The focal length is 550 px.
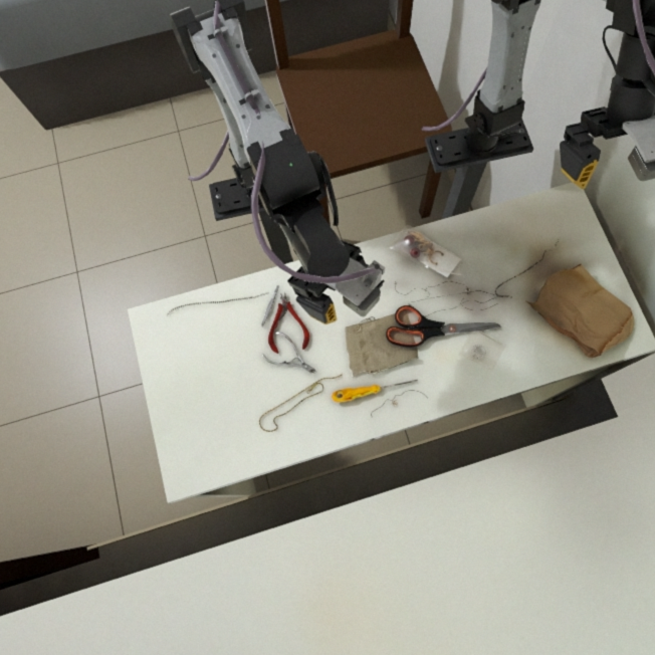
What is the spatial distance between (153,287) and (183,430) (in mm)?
1001

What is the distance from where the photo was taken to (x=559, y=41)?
3.601 feet

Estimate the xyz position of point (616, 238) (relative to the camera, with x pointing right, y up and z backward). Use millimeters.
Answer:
(584, 180, -1099)

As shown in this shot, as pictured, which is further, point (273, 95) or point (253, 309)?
point (273, 95)

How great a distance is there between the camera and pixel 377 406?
100.9cm

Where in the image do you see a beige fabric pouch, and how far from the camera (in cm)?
(372, 347), 103.9 cm

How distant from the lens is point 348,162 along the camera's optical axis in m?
1.481

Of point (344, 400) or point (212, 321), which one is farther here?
point (212, 321)

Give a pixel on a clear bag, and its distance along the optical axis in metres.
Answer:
[479, 354], 1.017 metres

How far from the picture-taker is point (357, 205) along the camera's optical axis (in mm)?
1957

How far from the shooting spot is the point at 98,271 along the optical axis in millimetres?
1932

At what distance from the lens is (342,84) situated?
5.100 ft

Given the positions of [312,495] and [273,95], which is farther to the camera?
[273,95]

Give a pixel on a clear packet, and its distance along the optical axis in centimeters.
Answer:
(446, 260), 107.3 centimeters

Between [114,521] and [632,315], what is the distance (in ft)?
4.958

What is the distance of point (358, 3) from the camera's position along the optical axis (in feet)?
6.404

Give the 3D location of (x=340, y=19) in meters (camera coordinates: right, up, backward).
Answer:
(0.046, 1.109, -1.996)

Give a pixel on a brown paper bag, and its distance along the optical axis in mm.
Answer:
(582, 318), 1001 mm

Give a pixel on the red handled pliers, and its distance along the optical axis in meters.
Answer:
[290, 308], 1.063 meters

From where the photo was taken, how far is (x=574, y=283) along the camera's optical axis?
40.16 inches

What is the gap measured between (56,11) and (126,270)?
795 millimetres

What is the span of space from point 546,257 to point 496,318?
165mm
